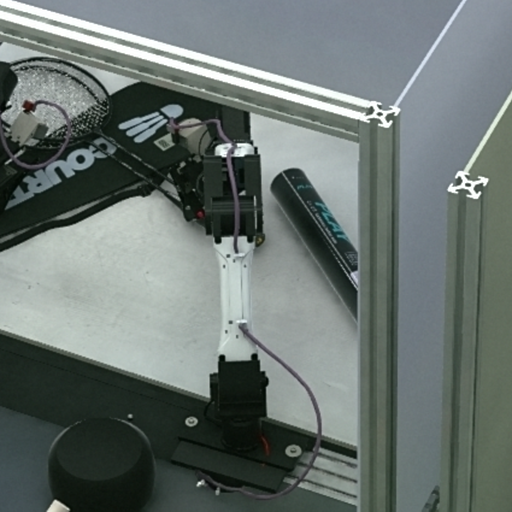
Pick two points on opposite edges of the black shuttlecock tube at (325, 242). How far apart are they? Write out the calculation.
Real size ≈ 6.7 cm
Opposite edges: (310, 253), (344, 231)
Size in pixels = √((344 − 310)² + (253 − 231)²) = 40 px
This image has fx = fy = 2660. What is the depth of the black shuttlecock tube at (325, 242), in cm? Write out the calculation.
Distance = focal length × real size ÷ size in pixels = 2660 × 6.7 ÷ 40 = 445.6 cm
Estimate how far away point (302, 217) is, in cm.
454.1
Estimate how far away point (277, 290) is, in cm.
449.4
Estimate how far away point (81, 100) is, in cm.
486.8
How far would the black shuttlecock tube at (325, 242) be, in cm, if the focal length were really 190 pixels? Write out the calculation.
Distance = focal length × real size ÷ size in pixels = 190 × 6.7 ÷ 40 = 31.8 cm
